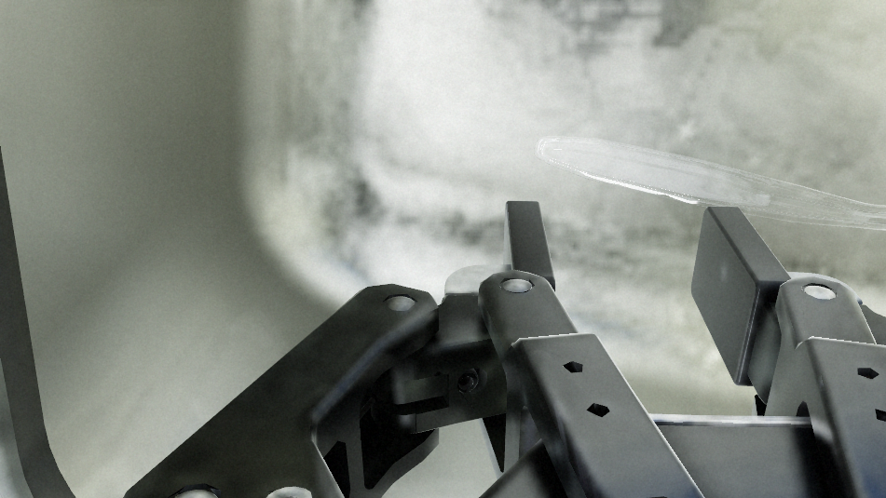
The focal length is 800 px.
Estimate the distance between the fingertips and pixel (625, 333).
(1) 14.1 in
(2) 7.1 in
(3) 3.6 in

3

Ignoring left-right and up-down, how far ahead of the fingers along the approach axis is pixel (553, 223)?
(1) 1.6 in
(2) 6.4 in
(3) 3.2 in

3

L/R offset to pixel (807, 237) from the tips?
(1) left by 3.0 in
(2) right by 3.0 in

2

Please estimate how far pixel (807, 237) lies ahead of the gripper tips along its pointing axis.
(1) 5.5 in
(2) 1.6 in
(3) 10.4 in
(4) 3.0 in

4

